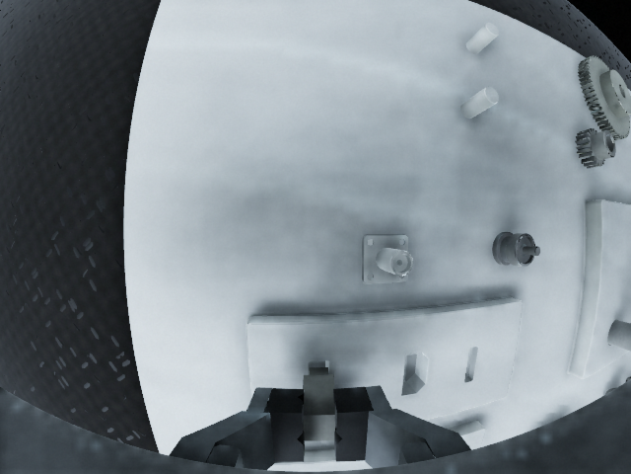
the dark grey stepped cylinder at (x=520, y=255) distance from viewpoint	0.10 meters
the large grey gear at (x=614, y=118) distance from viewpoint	0.11 meters
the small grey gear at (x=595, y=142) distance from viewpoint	0.10 meters
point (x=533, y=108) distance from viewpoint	0.11 meters
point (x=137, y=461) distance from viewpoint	0.03 meters
